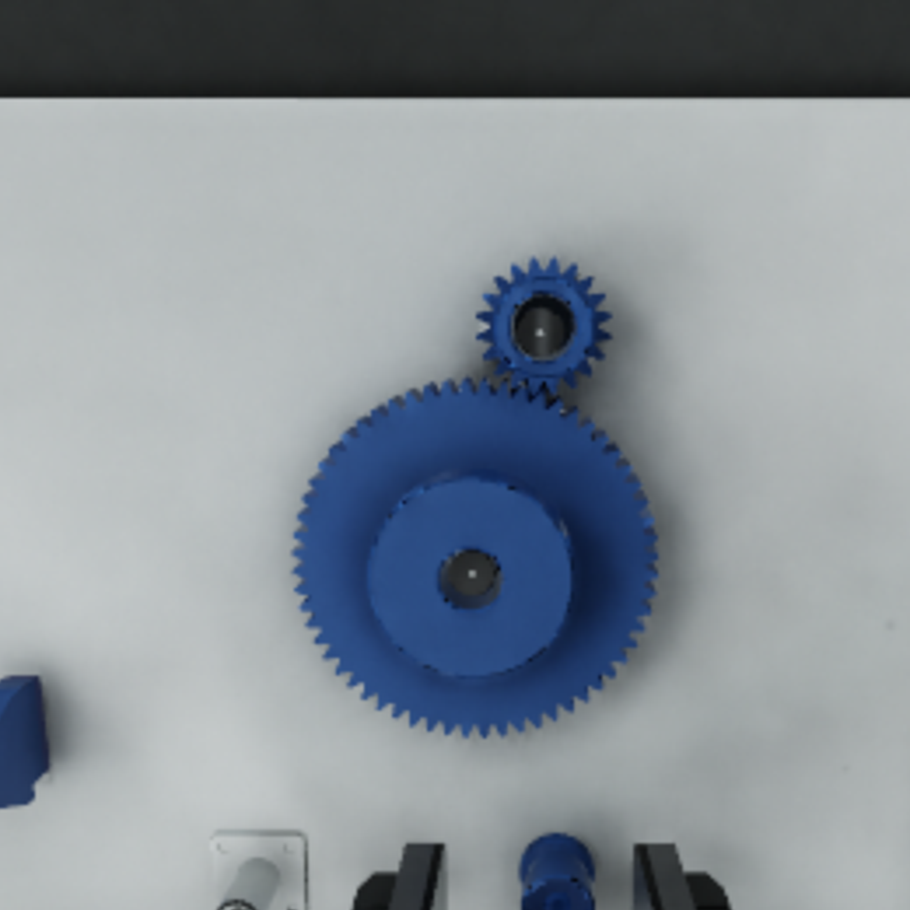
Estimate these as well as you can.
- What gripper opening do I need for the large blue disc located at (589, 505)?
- 61 mm
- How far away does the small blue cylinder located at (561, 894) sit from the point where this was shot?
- 193 mm
